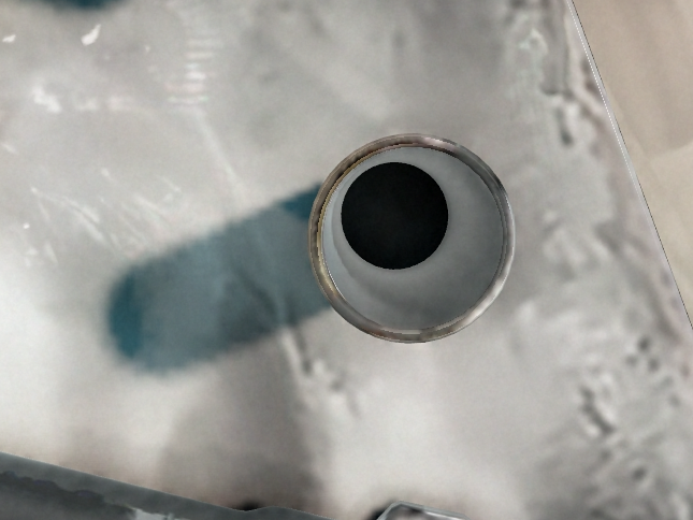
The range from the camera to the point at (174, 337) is 16.9 cm.
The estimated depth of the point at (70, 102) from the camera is 16.6 cm.
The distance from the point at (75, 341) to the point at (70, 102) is 4.3 cm.
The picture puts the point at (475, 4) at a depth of 16.3 cm.
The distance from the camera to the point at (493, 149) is 16.5 cm.
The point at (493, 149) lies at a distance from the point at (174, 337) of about 6.7 cm.
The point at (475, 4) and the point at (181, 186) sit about 6.1 cm from each other.
